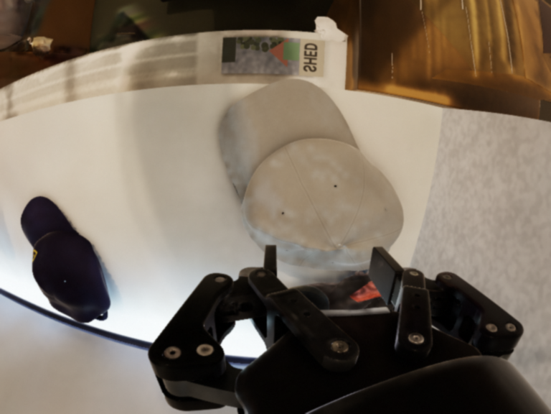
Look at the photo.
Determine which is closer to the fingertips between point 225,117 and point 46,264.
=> Point 225,117
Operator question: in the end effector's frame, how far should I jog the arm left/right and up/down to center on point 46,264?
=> Left 0.41 m / down 0.09 m
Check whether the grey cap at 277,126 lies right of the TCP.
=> No
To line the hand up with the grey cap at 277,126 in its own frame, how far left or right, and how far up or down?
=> Left 0.03 m / up 0.09 m
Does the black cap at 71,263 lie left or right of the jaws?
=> Left
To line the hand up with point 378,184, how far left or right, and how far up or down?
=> Right 0.08 m / up 0.03 m
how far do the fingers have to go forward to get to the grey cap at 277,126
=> 0.14 m
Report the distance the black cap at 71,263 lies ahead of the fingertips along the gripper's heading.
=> 0.14 m
